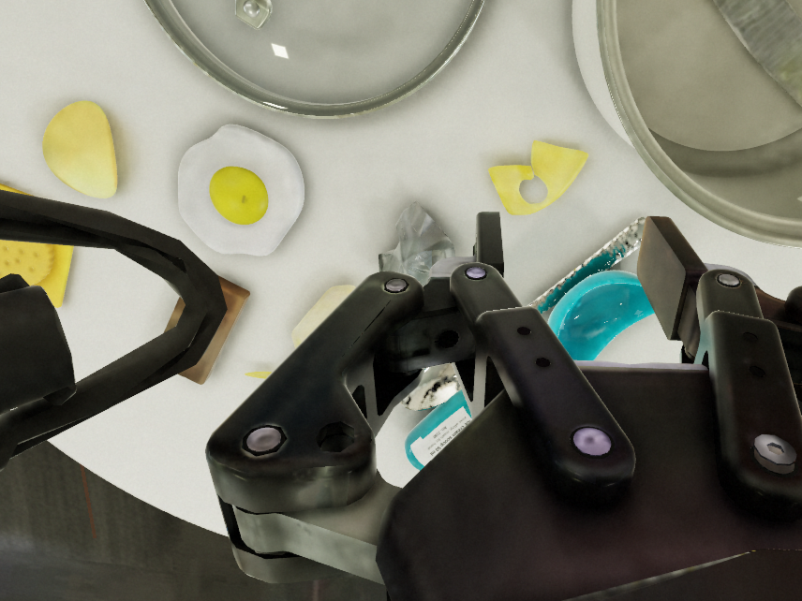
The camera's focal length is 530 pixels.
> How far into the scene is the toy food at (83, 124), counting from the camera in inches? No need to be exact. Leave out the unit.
11
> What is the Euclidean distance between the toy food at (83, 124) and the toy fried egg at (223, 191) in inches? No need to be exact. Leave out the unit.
3
